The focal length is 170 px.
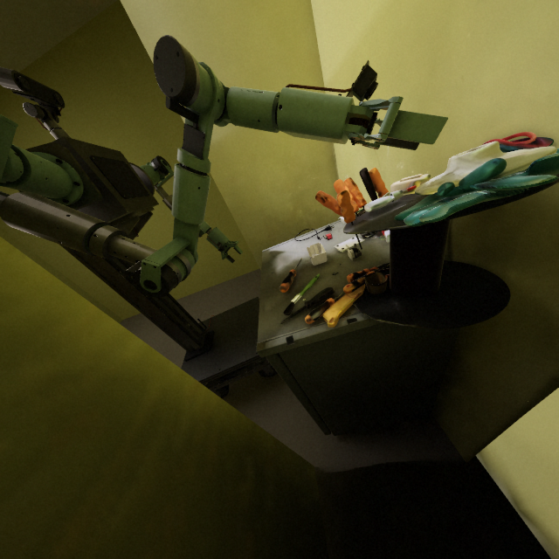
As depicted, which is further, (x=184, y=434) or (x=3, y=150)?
(x=3, y=150)

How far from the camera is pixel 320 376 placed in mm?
494

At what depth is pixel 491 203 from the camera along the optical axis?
0.17 meters

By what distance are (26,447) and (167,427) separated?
0.14 meters

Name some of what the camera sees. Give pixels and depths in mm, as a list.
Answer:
- teal glove (536,171): 143 mm
- yellow utility knife (342,305): 397 mm
- white open box (315,250): 646 mm

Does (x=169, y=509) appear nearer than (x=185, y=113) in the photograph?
Yes

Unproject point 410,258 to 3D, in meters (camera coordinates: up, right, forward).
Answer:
(0.037, 0.238, 0.303)

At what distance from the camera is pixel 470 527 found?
552mm

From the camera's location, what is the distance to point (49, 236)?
30.0 centimetres

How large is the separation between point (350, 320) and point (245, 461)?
0.39m

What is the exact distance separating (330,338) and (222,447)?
0.30m

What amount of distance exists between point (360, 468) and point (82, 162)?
1.54 metres

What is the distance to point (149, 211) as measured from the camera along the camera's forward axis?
76.8 centimetres

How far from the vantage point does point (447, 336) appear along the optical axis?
1.403 ft

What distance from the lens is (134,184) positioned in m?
0.70

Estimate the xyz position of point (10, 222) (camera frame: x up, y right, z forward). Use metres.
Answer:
(0.098, -0.461, 0.287)

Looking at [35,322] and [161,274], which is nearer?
[35,322]

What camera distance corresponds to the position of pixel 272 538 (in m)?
0.36
